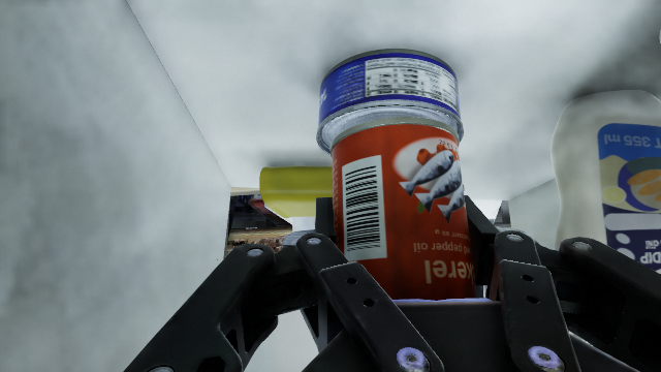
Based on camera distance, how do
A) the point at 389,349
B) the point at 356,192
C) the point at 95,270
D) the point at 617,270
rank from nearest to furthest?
the point at 389,349 → the point at 617,270 → the point at 356,192 → the point at 95,270

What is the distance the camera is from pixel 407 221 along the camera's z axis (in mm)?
126

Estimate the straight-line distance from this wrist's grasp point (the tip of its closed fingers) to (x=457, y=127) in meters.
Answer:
0.07

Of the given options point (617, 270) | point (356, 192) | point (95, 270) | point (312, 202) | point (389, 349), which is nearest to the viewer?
point (389, 349)

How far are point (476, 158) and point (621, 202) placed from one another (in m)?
0.14

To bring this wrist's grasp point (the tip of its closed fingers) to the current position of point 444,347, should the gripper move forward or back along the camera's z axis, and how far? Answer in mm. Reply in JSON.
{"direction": "back", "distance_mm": 90}

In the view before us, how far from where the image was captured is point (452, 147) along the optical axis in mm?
143

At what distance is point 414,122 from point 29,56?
12.3 centimetres

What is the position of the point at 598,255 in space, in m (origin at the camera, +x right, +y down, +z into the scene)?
(0.079, 0.021, 0.112)

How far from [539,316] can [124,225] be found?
0.569 ft

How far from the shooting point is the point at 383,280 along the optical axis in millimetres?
122

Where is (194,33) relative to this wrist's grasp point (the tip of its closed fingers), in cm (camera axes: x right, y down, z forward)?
(-9.5, -8.9, 1.8)

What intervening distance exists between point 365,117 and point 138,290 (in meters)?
0.15

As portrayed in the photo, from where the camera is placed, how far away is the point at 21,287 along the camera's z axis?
0.12m

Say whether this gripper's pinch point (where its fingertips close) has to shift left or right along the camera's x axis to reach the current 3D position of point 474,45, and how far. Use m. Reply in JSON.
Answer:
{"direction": "right", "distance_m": 0.046}

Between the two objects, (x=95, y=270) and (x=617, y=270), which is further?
(x=95, y=270)

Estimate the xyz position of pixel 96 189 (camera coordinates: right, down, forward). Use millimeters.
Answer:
(-95, 1, 154)

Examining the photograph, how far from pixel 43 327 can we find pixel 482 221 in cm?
15.6

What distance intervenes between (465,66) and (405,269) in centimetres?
13.8

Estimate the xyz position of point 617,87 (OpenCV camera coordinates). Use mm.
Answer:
(170, -59, 226)

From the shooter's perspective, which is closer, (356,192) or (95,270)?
(356,192)

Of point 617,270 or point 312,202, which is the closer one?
point 617,270

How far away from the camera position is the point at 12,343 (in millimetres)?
113

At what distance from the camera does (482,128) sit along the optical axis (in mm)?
282

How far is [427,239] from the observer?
0.12 m

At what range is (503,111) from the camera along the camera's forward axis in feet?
0.84

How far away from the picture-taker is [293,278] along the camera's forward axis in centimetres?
11.8
